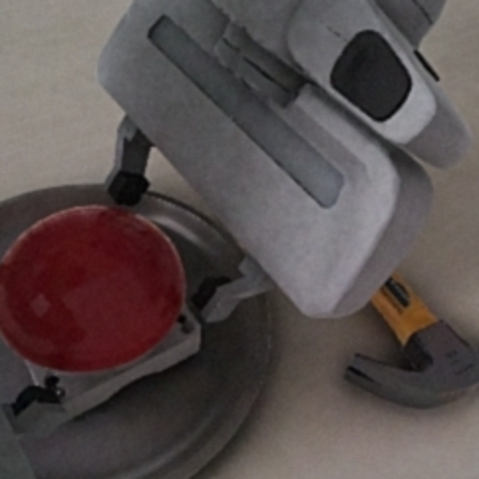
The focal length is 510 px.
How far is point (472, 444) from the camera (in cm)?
27.5
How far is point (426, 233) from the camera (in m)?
0.375
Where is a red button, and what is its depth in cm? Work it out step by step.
Pixel: (78, 277)
Endpoints: (8, 345), (178, 255)
Span in the image = √((178 - 8)² + (345 - 255)²) = 192 px
True span ≈ 8.5 cm
Depth = focal length · true span / span in the image = 510 · 8.5 / 192 = 22.6 cm
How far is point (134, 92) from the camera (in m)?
0.271
